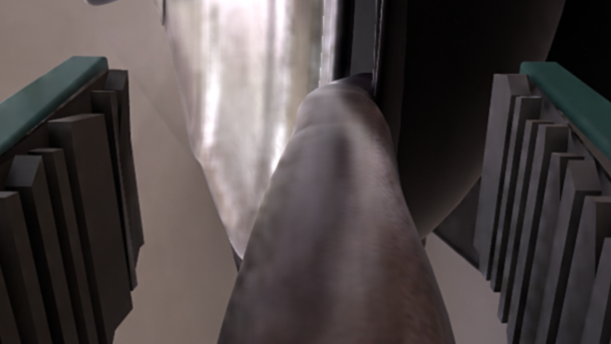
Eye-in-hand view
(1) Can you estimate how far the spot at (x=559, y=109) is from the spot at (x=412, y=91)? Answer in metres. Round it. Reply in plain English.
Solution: It's about 0.08 metres.
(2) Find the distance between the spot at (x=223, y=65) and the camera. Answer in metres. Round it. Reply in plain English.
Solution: Depth: 0.20 metres.
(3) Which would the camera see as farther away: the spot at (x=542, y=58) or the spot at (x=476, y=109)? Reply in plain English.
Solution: Farther: the spot at (x=542, y=58)
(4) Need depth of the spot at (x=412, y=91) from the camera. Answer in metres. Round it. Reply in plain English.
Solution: 0.14 metres or so.
